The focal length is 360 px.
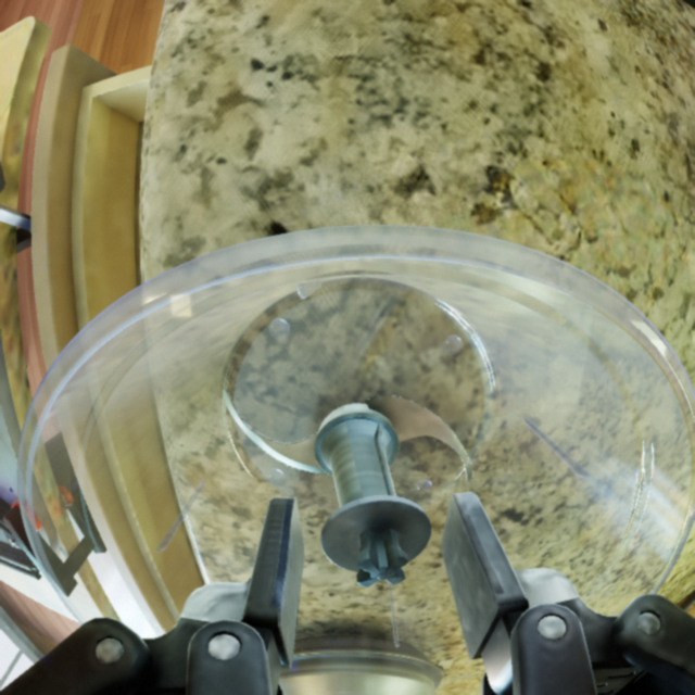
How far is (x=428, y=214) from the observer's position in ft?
0.421

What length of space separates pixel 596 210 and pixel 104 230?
0.999ft

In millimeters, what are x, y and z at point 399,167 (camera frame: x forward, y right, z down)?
(124, 19, -68)

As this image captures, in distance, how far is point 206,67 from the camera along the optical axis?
111 mm

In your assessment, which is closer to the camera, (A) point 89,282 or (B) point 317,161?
(B) point 317,161

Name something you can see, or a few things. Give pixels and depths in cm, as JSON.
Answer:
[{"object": "food processor blade", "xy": [350, 535], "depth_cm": 7.9}]

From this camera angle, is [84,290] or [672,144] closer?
[672,144]

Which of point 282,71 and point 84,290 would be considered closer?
point 282,71

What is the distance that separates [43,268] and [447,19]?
26.4 cm

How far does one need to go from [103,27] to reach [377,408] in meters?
1.684

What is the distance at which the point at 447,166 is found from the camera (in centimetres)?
12.3

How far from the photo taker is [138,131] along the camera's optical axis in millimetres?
234

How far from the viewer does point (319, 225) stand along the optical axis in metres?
0.130

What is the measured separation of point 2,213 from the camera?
16.1 cm

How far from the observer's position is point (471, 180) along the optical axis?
12.5cm

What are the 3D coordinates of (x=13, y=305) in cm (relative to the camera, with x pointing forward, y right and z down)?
(20.6, -27.5, -3.4)

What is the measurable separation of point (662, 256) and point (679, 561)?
11.92 inches

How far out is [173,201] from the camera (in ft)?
0.415
